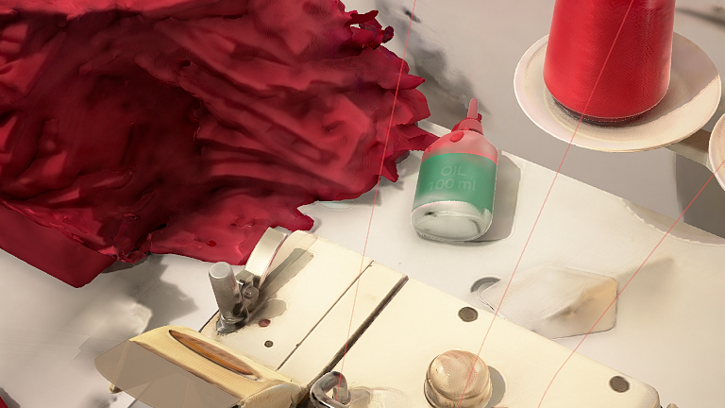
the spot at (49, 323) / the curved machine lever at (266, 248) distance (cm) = 31.1
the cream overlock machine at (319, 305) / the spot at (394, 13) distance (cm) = 52.9
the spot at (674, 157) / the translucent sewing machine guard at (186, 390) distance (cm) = 60.7
